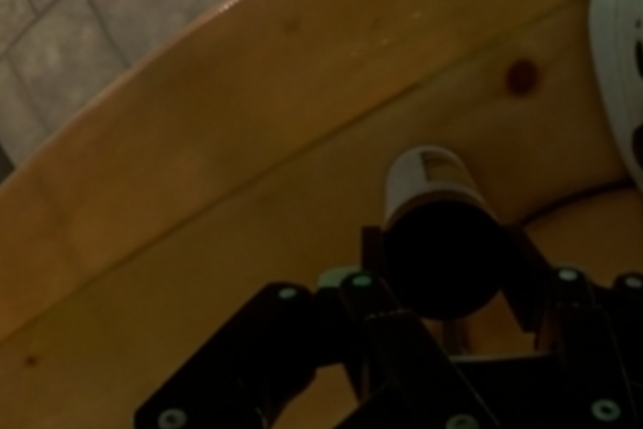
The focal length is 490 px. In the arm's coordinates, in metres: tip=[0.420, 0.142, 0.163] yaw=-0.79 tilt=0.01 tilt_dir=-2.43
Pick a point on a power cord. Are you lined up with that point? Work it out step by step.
Power cord: at (573, 199)
Going straight down, the gripper lands at: (417, 182)
Error right in the picture ≈ 0.084 m
Error up in the picture ≈ -0.007 m
Picture right, in the arm's axes = (cos(yaw), sin(yaw)) = (cos(-0.79), sin(-0.79)) = (0.704, -0.710)
Picture up, in the arm's axes = (-sin(yaw), cos(yaw)) = (0.710, 0.704)
Move = error right · picture right + error up · picture up = 0.084 · (0.704, -0.710) + (-0.007) · (0.710, 0.704) = (0.054, -0.065) m
New position = tip + move = (0.420, 0.142) + (0.054, -0.065) = (0.474, 0.077) m
Length of the move = √(0.054² + (-0.065)²) = 0.085 m
Lined up (within 0.02 m)? 0.085 ≥ 0.02, so no
